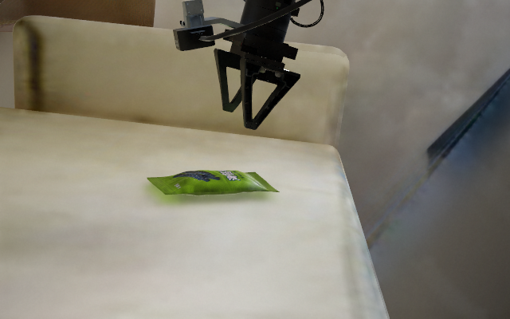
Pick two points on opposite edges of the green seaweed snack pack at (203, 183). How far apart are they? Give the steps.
True size ~ 15.0 cm
Edge pixels: (151, 183), (268, 183)
Apparent size = 268 - 151 = 117 px
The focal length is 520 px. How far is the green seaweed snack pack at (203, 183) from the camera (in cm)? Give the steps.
Depth = focal length * true size / apparent size = 520 * 15.0 / 117 = 66.7 cm
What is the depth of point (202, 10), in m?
0.571
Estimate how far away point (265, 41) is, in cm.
57.8
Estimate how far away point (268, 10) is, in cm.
59.4
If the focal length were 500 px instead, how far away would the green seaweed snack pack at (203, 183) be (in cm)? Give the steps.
Depth = focal length * true size / apparent size = 500 * 15.0 / 117 = 64.1 cm
